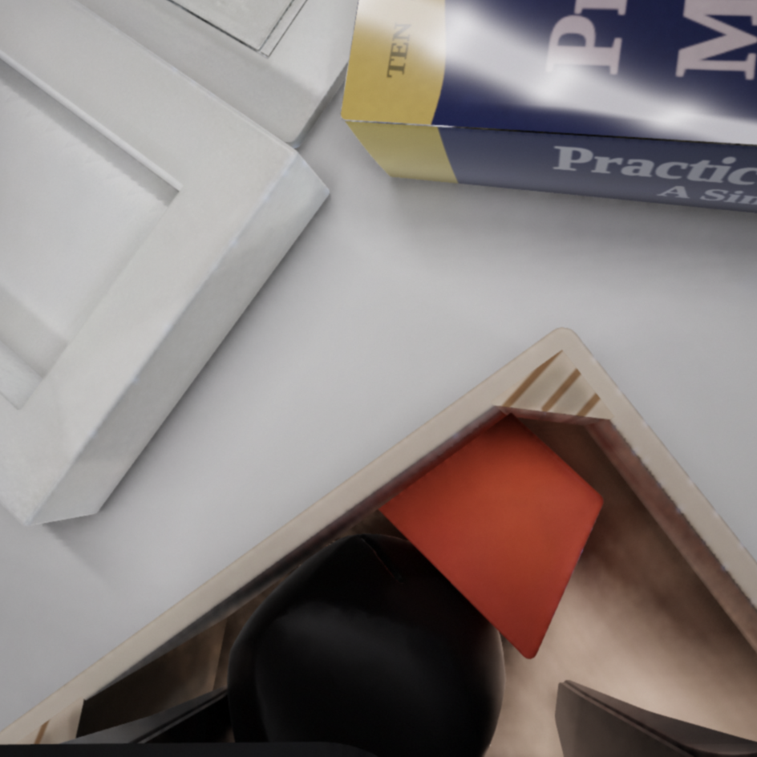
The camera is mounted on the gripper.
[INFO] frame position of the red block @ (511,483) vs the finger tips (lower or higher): Higher.
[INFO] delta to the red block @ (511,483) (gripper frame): 2.2 centimetres right; 5.3 centimetres up; 0.5 centimetres forward.
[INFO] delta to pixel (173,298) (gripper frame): 5.6 centimetres left; 7.6 centimetres up; 5.2 centimetres forward.
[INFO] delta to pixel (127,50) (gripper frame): 7.2 centimetres left; 13.3 centimetres up; 8.9 centimetres forward.
